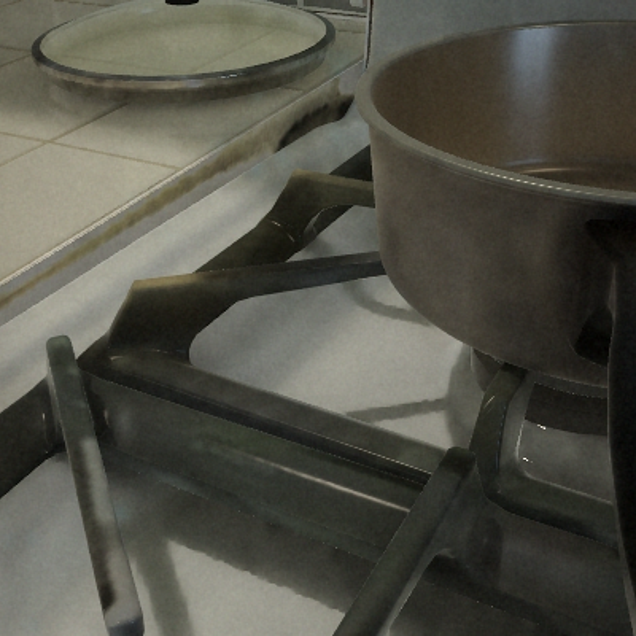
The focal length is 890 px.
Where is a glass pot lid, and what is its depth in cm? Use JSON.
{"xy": [145, 50], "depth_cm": 45.3}
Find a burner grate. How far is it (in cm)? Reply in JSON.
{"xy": [531, 573], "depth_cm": 19.9}
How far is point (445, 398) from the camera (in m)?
0.31
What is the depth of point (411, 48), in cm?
28.5
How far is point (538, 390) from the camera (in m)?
0.28
